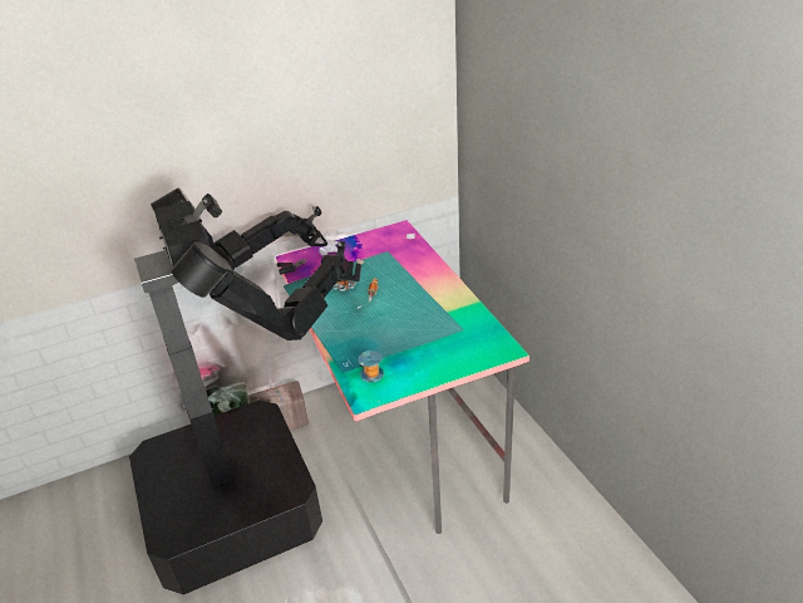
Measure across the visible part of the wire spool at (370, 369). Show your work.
Physical span ≈ 9.8 cm
Edge pixels: (369, 350), (372, 381)
Span in pixels = √((372 − 369)² + (381 − 350)²) = 31 px
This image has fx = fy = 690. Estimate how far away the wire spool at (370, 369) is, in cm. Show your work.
Distance from the camera = focal length × physical span ÷ span in pixels = 690 × 9.8 ÷ 31 = 218.1 cm
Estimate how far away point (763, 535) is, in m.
1.926
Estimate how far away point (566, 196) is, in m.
2.307
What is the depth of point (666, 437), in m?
2.197
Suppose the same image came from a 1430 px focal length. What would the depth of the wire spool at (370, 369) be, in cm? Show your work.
Distance from the camera = focal length × physical span ÷ span in pixels = 1430 × 9.8 ÷ 31 = 452.1 cm
